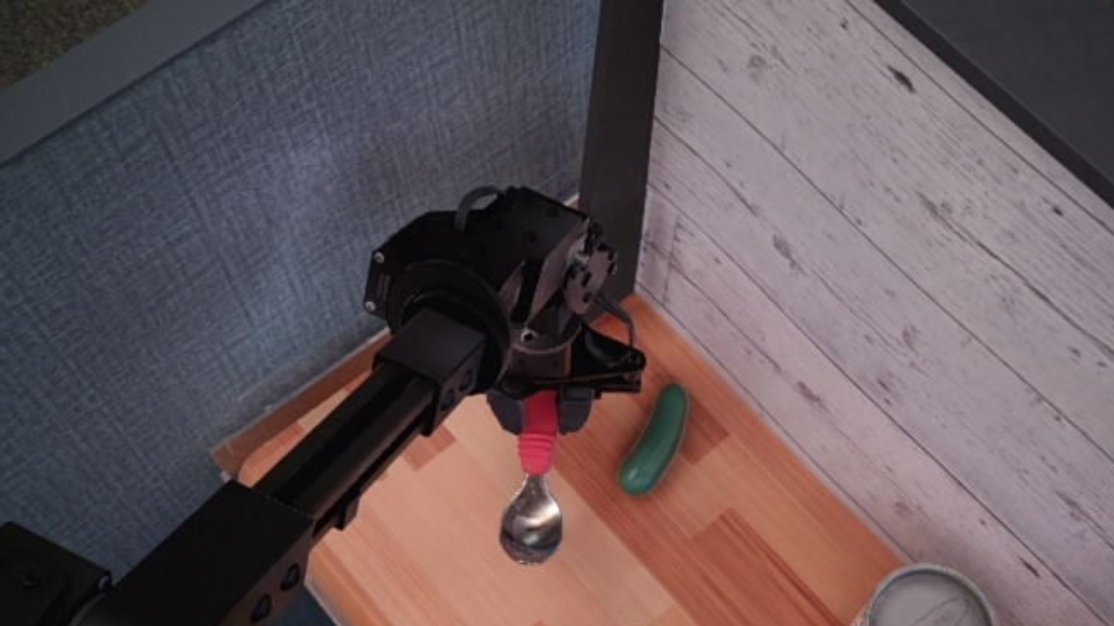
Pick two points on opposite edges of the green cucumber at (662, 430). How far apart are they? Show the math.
Real size ≈ 6.9 cm
Opposite edges: (629, 495), (684, 389)
Size in the image = √((684 - 629)² + (495 - 389)²) = 119 px
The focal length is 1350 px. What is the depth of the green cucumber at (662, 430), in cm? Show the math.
Depth = focal length × real size / size in the image = 1350 × 6.9 / 119 = 78.3 cm
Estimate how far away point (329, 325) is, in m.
0.763
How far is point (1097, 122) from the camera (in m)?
0.420
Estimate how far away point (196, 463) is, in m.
0.760
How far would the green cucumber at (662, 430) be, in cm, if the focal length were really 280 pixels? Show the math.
Depth = focal length × real size / size in the image = 280 × 6.9 / 119 = 16.2 cm
